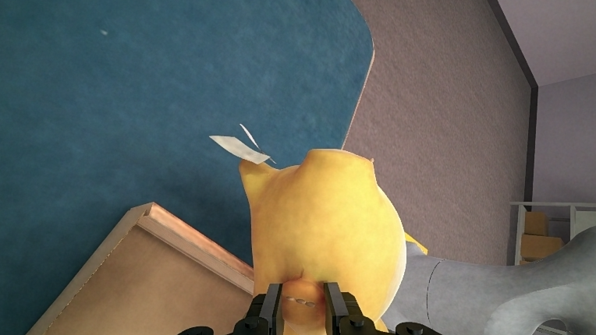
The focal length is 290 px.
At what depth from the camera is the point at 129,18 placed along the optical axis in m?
0.34

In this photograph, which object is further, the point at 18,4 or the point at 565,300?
the point at 565,300

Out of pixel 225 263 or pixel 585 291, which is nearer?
pixel 225 263

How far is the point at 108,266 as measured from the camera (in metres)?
0.30

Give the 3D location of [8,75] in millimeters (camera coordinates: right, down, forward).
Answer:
(-273, -87, 270)

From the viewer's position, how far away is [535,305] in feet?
1.05

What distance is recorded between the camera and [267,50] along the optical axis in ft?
1.49

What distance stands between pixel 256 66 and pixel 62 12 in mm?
229

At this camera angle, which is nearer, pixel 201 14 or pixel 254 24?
pixel 201 14

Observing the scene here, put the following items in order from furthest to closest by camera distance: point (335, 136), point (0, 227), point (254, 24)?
point (335, 136)
point (254, 24)
point (0, 227)

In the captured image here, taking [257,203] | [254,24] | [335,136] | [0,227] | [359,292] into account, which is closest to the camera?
[359,292]

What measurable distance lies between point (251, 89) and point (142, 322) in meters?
0.33

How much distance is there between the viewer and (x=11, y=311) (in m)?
0.26

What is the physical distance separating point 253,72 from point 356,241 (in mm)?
353

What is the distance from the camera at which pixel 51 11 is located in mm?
292

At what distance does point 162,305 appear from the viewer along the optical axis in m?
0.33

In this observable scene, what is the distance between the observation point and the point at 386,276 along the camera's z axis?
158 mm

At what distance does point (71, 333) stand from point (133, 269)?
7.4cm

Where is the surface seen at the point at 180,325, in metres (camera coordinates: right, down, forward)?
(-0.141, 0.189, 0.343)

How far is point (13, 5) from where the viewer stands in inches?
10.83

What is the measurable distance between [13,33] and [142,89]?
4.54 inches

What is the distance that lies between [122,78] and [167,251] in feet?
0.68

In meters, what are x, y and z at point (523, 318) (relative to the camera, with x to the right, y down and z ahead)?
(0.261, 0.175, 0.332)
